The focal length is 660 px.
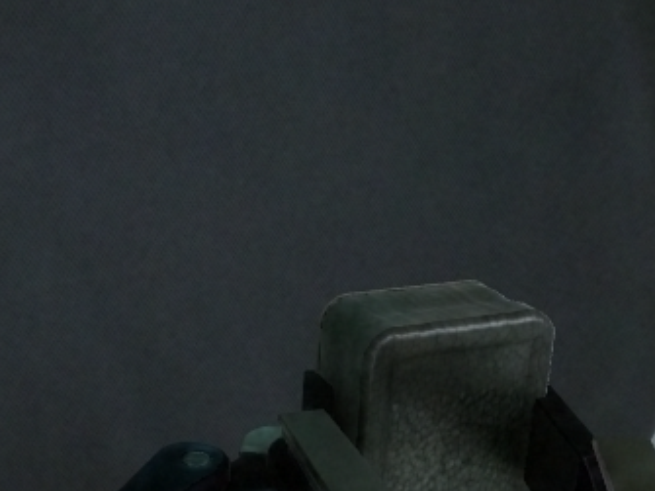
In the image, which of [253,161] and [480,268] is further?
[480,268]

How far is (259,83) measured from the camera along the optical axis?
10.60 inches

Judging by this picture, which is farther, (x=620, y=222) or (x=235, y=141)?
(x=620, y=222)

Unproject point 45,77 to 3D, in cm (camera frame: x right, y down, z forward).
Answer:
(-10.5, -6.3, 24.2)

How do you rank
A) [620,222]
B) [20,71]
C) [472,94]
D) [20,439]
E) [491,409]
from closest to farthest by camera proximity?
[491,409]
[20,71]
[20,439]
[472,94]
[620,222]

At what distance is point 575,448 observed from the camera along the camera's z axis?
0.133m

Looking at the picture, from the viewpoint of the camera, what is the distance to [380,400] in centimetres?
13.9

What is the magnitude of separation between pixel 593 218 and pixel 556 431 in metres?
0.224

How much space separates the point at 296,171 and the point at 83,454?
154 mm

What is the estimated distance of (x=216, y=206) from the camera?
275 millimetres

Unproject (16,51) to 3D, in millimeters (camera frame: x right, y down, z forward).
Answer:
(-113, -71, 236)

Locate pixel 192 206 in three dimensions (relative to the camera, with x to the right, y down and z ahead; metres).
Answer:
(-0.056, -0.016, 0.272)

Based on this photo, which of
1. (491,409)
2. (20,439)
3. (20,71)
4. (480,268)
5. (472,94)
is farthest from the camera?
(480,268)

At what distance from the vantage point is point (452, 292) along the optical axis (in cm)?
16.4

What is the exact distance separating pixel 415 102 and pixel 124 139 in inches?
4.99

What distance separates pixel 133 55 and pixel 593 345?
272mm

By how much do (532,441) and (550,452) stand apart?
11mm

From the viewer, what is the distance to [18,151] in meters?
0.245

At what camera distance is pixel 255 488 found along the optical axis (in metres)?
0.115

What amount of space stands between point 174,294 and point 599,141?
0.717 ft

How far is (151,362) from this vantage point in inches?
11.02

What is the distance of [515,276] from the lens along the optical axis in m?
0.333

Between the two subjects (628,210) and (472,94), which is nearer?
(472,94)
